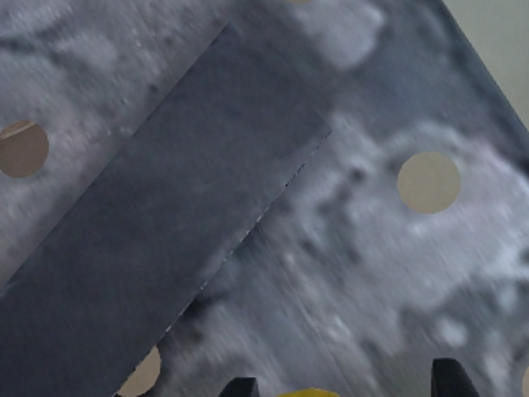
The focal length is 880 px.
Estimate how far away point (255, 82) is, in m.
0.17
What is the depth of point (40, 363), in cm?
15.9
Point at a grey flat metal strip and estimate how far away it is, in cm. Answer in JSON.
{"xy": [71, 299], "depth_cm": 16.2}
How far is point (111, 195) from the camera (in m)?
0.17
